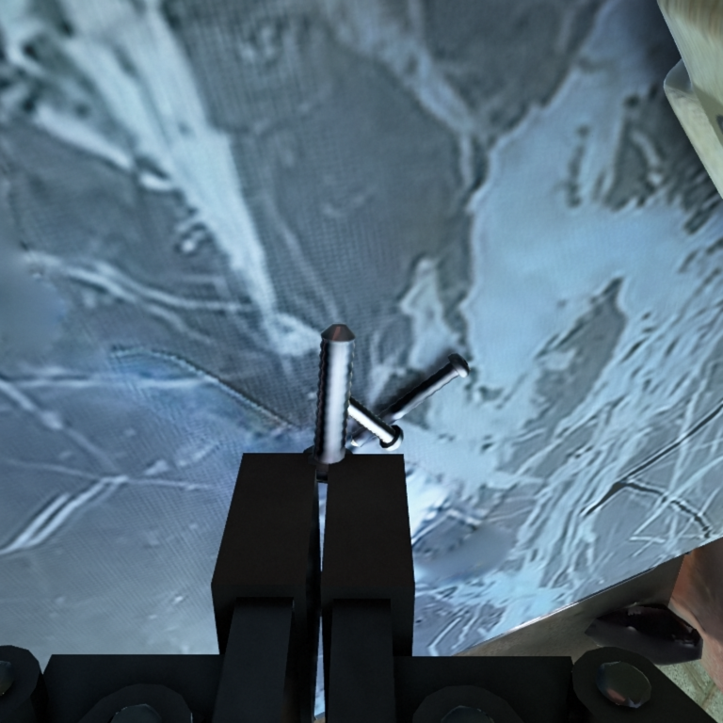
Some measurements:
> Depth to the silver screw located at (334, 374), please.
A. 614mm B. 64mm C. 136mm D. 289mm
B.
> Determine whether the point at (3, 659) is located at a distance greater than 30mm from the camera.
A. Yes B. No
A.
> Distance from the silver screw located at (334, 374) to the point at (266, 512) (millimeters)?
13mm
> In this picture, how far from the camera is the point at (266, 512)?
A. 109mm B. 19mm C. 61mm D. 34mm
C.
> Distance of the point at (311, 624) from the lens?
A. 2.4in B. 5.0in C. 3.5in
A.
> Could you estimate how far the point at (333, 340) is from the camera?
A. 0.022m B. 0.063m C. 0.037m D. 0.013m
B.
